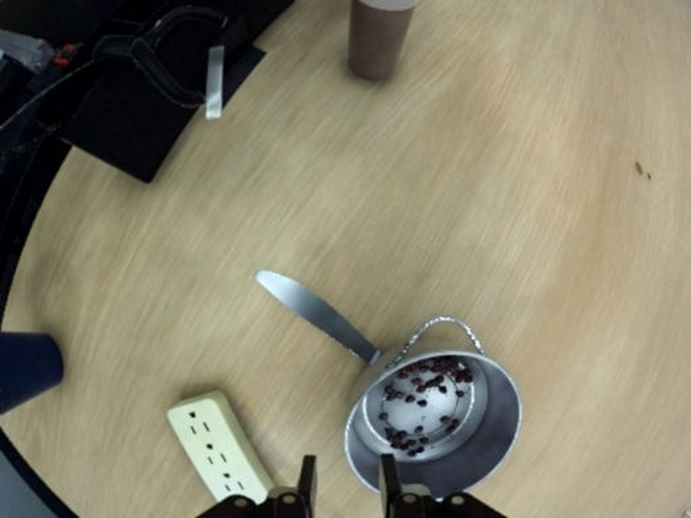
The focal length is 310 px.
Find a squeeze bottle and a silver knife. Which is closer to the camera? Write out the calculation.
Squeeze bottle: at (382, 26), depth ≈ 17.5 cm
Silver knife: at (315, 309), depth ≈ 22.9 cm
Compare the depths: 17.5 < 22.9
Closer: squeeze bottle
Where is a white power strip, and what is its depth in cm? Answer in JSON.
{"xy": [215, 421], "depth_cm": 19.8}
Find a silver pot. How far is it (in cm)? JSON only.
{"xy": [489, 436], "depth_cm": 19.6}
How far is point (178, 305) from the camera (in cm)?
22.5
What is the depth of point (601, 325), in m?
0.24
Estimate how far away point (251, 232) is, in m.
0.23
